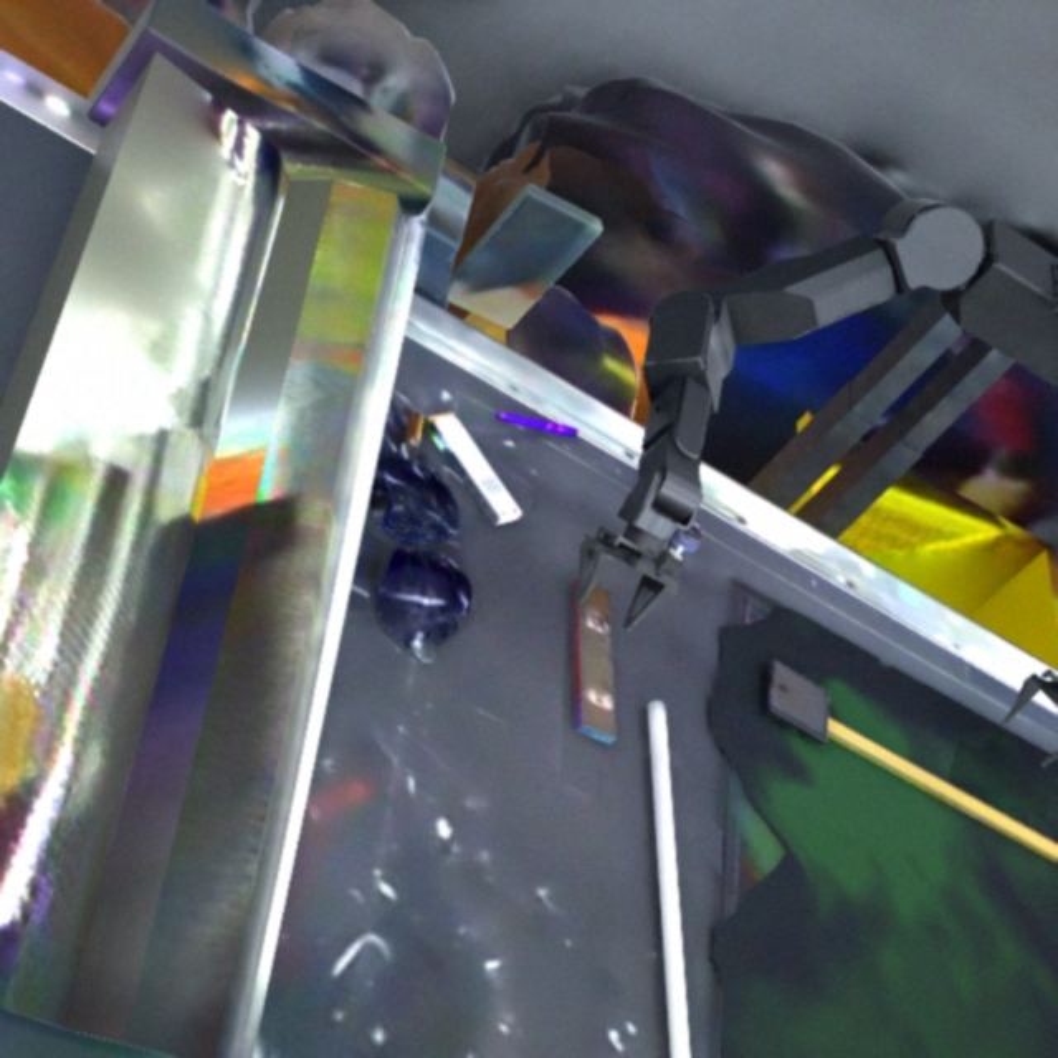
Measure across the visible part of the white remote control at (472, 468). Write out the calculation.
Actual size ≈ 17.6 cm
Opposite edges: (435, 415), (509, 522)
Size in pixels = √((509 - 435)² + (522 - 415)²) = 130 px
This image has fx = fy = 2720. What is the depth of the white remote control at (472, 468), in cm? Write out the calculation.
Distance from the camera = focal length · actual size / size in pixels = 2720 · 17.6 / 130 = 368.2 cm
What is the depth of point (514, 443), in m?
3.696
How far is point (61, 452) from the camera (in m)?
2.916
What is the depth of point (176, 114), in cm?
346.2
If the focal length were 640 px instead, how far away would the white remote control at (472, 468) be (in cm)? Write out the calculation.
Distance from the camera = focal length · actual size / size in pixels = 640 · 17.6 / 130 = 86.6 cm
